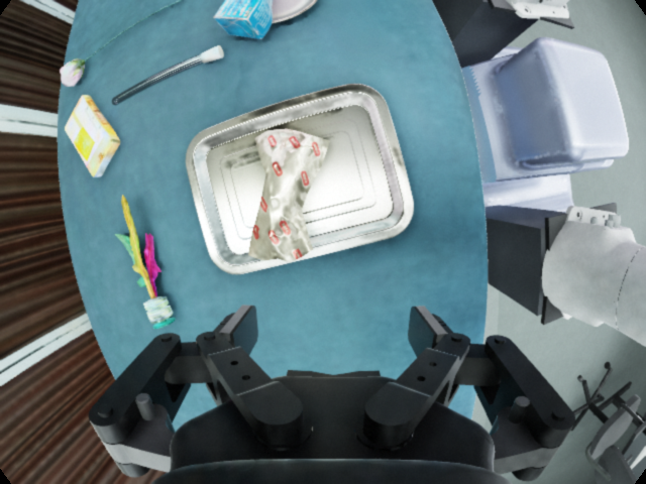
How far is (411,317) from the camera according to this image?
13.9cm

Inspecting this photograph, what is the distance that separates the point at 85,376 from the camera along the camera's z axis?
1.272 ft

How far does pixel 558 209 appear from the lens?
1.984ft

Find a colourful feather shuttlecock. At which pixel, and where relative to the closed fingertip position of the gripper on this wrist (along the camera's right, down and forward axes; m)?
[153,305], offset (-0.235, 0.042, 0.163)

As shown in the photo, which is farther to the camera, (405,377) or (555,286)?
(555,286)

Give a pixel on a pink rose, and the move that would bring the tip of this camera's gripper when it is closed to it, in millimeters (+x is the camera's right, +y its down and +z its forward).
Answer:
(70, 75), offset (-447, -335, 110)

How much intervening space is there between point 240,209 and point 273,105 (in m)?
0.129

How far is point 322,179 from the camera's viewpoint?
30.7 cm

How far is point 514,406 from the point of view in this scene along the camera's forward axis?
55 mm

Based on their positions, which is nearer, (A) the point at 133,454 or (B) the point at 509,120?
(A) the point at 133,454

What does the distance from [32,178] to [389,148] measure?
684 mm

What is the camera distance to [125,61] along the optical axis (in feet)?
0.947

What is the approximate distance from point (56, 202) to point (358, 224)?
0.652 meters

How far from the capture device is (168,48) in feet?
0.935

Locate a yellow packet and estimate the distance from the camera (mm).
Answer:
(92, 139), 293 mm

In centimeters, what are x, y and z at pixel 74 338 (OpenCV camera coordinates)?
(-56.3, 21.8, 40.4)

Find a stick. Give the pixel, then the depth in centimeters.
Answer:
[169,74], 28.0 centimeters

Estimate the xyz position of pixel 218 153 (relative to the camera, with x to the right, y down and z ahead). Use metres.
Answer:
(-0.129, -0.109, 0.308)

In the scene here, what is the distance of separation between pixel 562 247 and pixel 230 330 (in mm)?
413

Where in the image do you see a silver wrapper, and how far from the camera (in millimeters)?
(291,240), 288 millimeters

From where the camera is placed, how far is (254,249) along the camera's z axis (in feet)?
0.986

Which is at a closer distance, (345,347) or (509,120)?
(345,347)
